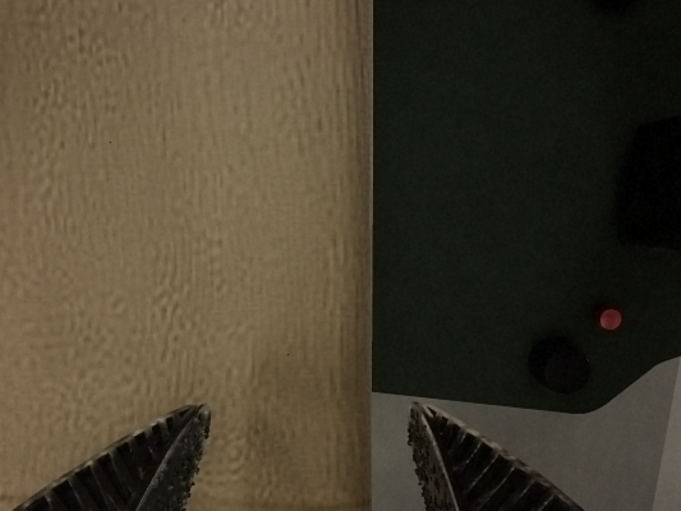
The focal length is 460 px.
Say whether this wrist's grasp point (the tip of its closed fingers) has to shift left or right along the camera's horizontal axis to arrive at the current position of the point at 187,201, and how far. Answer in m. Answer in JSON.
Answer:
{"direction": "left", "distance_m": 0.030}

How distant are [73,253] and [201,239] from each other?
33 mm

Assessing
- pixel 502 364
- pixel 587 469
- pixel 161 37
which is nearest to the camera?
pixel 161 37

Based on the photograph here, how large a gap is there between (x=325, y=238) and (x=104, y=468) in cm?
6.6

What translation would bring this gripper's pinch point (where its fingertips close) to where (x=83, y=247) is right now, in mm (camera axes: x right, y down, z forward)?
(-56, -38, 1)

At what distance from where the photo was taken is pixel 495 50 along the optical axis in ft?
1.835

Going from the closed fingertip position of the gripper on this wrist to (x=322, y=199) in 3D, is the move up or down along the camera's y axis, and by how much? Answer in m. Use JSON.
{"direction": "up", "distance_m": 0.049}

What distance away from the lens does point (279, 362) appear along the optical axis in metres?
0.115

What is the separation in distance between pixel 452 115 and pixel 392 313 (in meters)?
0.257

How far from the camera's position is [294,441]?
0.383ft

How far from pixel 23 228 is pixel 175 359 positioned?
1.96 inches

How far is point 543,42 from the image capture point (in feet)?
1.833

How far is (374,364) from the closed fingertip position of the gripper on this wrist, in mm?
502

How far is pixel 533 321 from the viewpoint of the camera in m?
0.596

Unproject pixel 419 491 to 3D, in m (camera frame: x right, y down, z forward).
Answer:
(0.166, 0.495, 0.970)

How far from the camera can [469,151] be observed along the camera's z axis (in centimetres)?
57.2

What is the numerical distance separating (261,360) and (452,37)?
0.550m

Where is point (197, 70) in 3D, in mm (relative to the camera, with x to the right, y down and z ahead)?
(-34, -43, 108)

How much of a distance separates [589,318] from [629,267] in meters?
0.081

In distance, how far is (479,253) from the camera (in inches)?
23.07

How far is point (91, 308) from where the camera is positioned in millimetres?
115

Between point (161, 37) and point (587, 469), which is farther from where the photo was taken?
point (587, 469)

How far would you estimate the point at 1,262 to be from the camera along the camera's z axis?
114mm

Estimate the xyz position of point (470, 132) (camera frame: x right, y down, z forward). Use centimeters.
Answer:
(16.0, -15.2, 56.9)

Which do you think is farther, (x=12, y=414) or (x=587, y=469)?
(x=587, y=469)

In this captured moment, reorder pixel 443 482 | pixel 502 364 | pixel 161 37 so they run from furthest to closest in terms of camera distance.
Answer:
1. pixel 502 364
2. pixel 161 37
3. pixel 443 482

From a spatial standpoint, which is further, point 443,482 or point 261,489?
point 261,489
